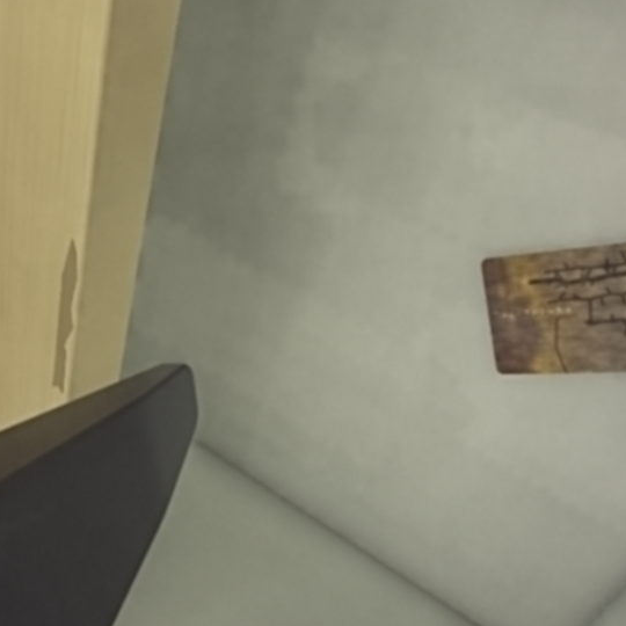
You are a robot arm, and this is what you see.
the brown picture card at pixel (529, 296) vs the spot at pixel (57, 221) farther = brown picture card at pixel (529, 296)
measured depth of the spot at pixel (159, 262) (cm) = 28
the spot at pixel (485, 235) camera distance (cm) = 19
